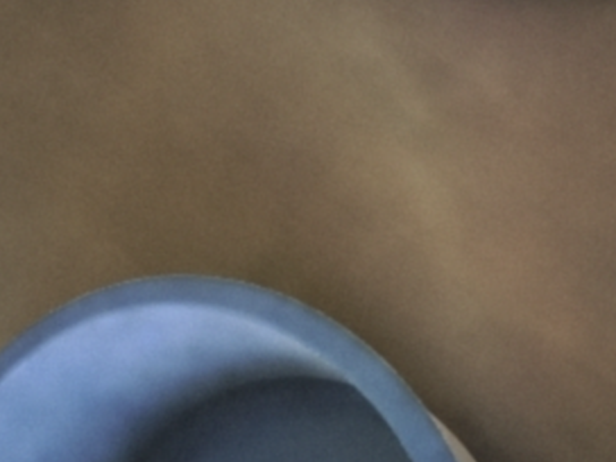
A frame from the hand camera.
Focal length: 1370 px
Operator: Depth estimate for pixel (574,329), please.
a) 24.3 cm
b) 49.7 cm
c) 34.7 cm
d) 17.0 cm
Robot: c)
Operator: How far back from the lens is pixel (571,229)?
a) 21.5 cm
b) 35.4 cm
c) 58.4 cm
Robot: b)
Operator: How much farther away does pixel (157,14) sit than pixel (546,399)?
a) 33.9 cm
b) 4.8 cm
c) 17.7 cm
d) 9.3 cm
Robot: d)
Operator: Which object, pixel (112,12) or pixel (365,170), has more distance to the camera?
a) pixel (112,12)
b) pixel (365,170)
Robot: a)
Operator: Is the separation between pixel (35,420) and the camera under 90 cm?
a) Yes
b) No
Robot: a)
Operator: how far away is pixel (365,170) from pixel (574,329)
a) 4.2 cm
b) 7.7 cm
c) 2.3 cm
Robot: b)
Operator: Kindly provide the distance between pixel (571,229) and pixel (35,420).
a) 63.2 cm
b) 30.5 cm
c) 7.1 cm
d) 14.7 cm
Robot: d)
